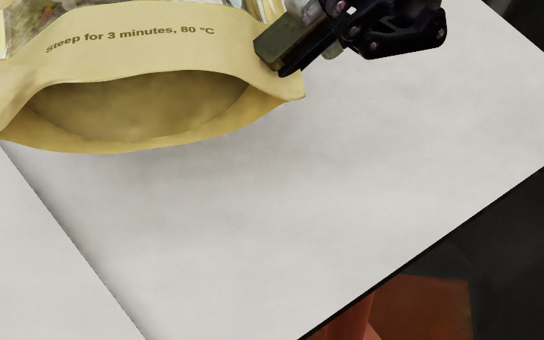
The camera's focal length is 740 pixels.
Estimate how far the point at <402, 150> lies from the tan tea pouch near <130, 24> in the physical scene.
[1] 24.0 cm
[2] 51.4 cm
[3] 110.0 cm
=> [1] 24.0 cm
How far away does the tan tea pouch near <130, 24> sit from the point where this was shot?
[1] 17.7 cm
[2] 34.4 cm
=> [2] 34.4 cm
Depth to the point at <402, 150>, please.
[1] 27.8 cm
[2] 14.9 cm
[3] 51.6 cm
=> [3] 51.6 cm
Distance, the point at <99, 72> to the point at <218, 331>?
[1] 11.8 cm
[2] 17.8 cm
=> [2] 17.8 cm
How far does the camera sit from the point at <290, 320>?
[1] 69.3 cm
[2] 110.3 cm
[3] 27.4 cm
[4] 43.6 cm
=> [4] 43.6 cm
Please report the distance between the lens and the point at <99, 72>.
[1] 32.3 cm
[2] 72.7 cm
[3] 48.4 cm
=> [1] 32.3 cm
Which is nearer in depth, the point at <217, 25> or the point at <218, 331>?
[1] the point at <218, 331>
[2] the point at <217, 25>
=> [2] the point at <217, 25>
